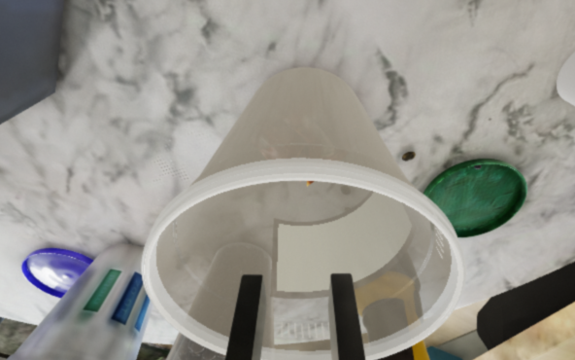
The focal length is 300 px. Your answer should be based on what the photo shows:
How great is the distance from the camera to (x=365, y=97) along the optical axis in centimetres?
20.7

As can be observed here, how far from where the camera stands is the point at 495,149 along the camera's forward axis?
0.742 ft

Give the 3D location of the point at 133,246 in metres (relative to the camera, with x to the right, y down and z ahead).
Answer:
(-0.153, 0.065, 0.317)

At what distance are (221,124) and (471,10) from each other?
181 mm

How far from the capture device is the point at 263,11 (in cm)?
17.6

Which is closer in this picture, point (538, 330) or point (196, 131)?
point (196, 131)

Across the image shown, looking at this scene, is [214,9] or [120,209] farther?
[120,209]

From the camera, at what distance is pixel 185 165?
25.4 centimetres

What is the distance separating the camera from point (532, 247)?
29.4cm

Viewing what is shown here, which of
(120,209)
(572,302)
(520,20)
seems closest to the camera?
(520,20)

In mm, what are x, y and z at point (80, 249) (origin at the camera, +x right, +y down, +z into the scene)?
(-212, 69, 329)

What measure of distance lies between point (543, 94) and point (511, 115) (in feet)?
0.075

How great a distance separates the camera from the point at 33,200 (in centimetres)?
28.8

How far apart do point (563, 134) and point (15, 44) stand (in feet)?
1.177

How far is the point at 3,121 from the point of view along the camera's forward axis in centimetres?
18.2

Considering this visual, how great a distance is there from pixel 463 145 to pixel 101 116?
27.7cm

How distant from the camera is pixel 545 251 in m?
0.296

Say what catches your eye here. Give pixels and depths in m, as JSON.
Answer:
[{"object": "green lid", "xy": [469, 199], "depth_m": 0.255}]
